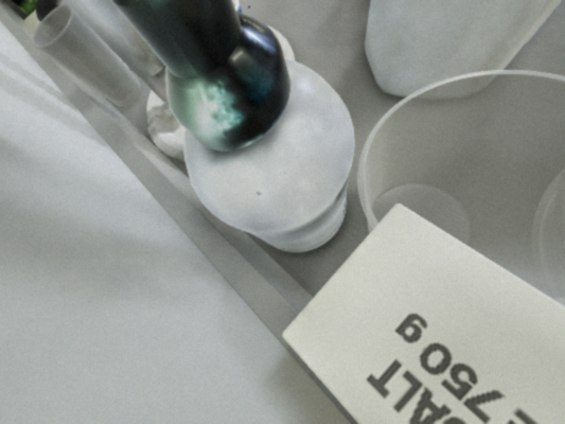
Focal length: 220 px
Could you estimate how far the spot at [272, 214] is from the camera (inches)?
=> 4.3
i need the depth for the spot at [369, 89]
Use inches.
=> 10.6
Between the spot at [369, 89] and the spot at [174, 282], what's the distance (inches)?
=> 11.3
So how much further back is the spot at [340, 39] than the spot at [224, 287], then (inches)?
=> 6.6
How far is the spot at [174, 282] from where the picture was taken (inches)?
=> 3.7
The spot at [274, 304] to the spot at [267, 193], how far (inches)?
=> 2.8
